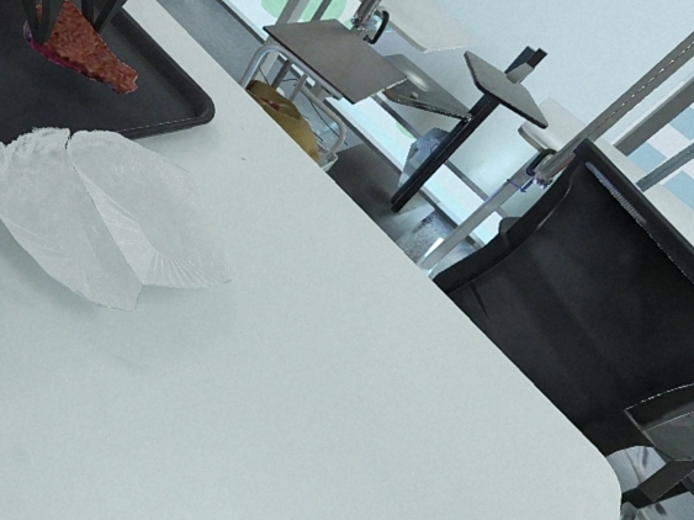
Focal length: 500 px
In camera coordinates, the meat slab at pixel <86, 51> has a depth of 455 mm.
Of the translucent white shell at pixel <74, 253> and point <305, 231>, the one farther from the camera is point <305, 231>.
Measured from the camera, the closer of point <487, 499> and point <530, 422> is point <487, 499>.
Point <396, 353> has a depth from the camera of 546 mm.
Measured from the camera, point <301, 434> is 416 mm away.
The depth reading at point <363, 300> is 567 mm.
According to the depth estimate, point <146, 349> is 374 mm from the camera.
